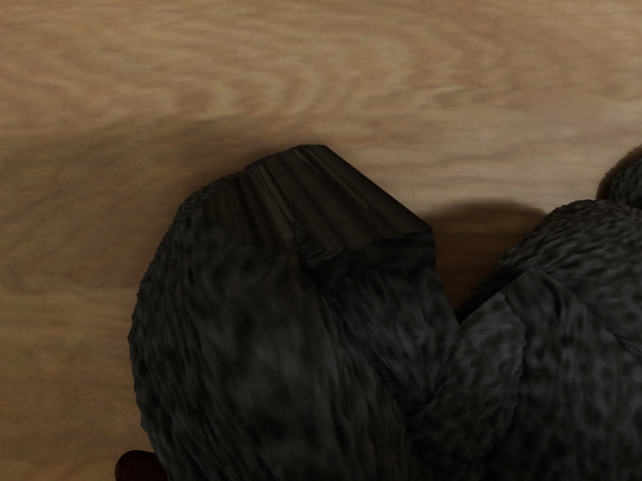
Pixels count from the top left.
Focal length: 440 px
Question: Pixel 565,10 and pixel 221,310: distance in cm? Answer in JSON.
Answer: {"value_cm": 13.7}

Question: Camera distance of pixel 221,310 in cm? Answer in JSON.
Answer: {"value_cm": 6.6}

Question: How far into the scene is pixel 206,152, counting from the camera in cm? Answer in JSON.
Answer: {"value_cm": 13.3}

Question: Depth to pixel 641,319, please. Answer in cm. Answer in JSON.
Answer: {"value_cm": 7.9}

